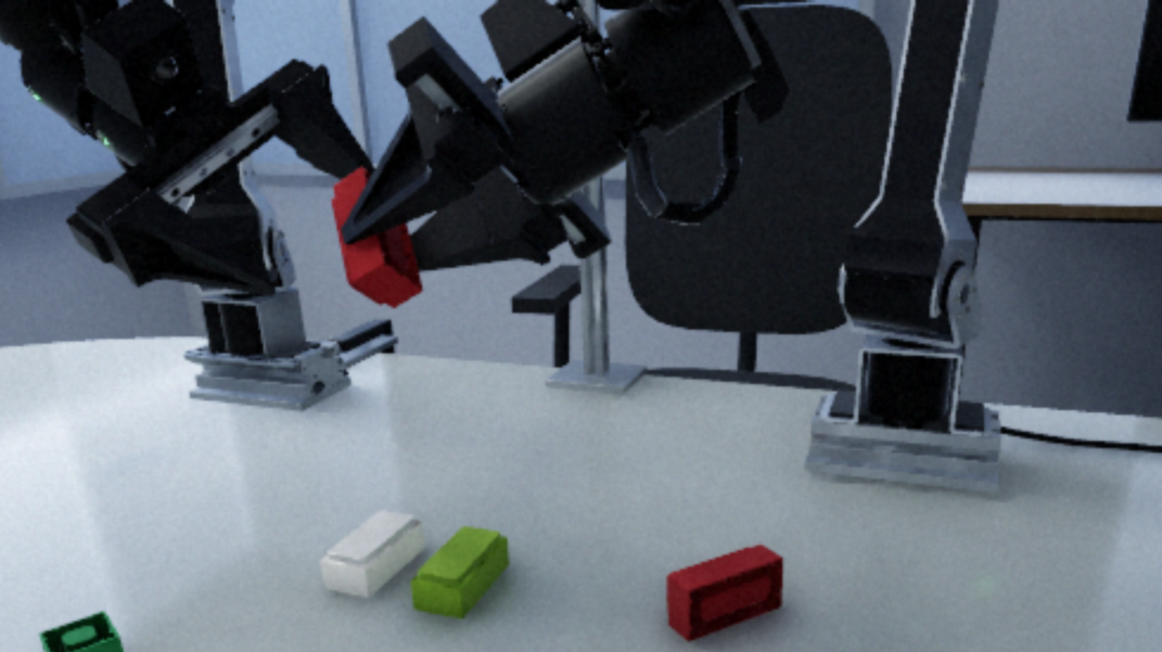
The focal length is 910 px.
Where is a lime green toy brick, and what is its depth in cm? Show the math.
Pixel: (484, 558)
Edge pixels: (426, 611), (494, 531)
Size in pixels = √((494 - 426)² + (611 - 531)²) = 105 px
Real size ≈ 6.5 cm
Depth = focal length · real size / size in pixels = 910 · 6.5 / 105 = 56.3 cm
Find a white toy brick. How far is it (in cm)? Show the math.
Pixel: (380, 541)
Edge pixels: (331, 590), (412, 517)
Size in pixels = √((412 - 331)² + (590 - 517)²) = 109 px
Real size ≈ 6.6 cm
Depth = focal length · real size / size in pixels = 910 · 6.6 / 109 = 55.1 cm
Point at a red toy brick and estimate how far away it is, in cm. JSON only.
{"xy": [390, 264], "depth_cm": 44.6}
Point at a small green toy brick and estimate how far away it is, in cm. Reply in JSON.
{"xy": [65, 648], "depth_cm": 46.2}
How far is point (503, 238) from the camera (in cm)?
44.9
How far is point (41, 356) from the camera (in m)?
1.032
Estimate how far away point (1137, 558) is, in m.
0.549
